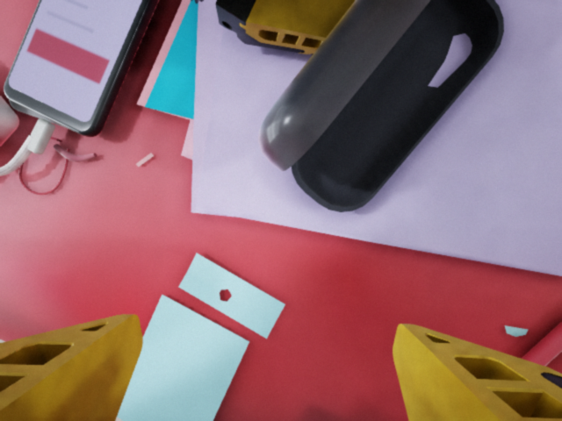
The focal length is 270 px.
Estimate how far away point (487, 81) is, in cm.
14.4
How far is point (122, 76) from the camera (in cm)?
16.9
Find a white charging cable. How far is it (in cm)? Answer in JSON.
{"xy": [46, 131], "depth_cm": 17.4}
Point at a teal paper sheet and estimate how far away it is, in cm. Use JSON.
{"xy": [169, 97], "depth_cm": 17.1}
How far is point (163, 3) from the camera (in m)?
0.18
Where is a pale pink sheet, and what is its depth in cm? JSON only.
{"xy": [147, 89], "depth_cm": 17.1}
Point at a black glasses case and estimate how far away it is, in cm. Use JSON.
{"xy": [359, 74], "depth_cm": 9.0}
